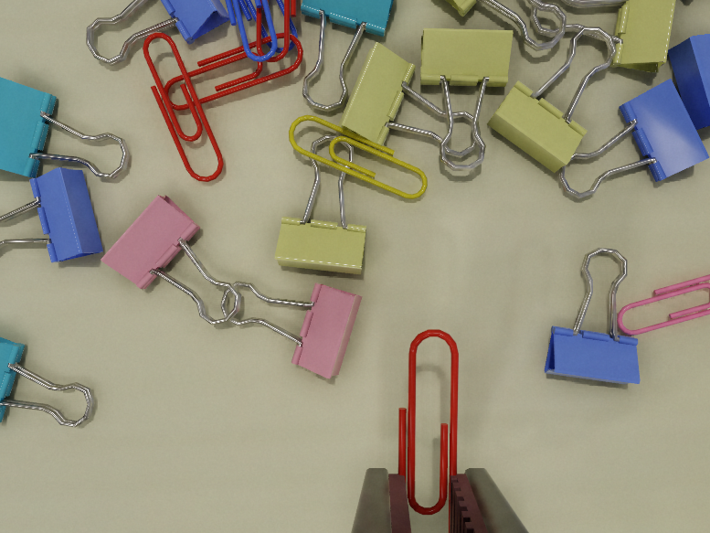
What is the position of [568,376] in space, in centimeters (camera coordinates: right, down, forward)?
(5.0, 2.6, 14.9)

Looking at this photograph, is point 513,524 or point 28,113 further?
point 28,113

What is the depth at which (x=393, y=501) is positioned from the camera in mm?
108

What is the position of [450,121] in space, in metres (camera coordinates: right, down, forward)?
(0.021, -0.032, 0.145)

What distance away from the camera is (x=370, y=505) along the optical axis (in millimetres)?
105

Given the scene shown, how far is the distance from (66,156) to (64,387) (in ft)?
0.173

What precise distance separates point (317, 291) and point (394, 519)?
60 millimetres

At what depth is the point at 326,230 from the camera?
148 millimetres

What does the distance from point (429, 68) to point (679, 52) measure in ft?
0.183

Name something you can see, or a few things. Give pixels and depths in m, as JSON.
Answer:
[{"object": "blue binder clip", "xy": [70, 201], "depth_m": 0.146}, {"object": "red paper clip", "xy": [442, 466], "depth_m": 0.119}, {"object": "yellow binder clip", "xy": [485, 48], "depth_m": 0.143}]

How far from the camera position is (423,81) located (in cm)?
14.7

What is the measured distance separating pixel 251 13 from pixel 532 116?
0.067 meters

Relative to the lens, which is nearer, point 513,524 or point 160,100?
point 513,524

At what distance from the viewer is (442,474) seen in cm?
11.9

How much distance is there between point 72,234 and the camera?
0.476ft

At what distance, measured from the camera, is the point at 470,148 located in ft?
0.483

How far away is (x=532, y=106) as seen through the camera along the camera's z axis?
5.70 inches
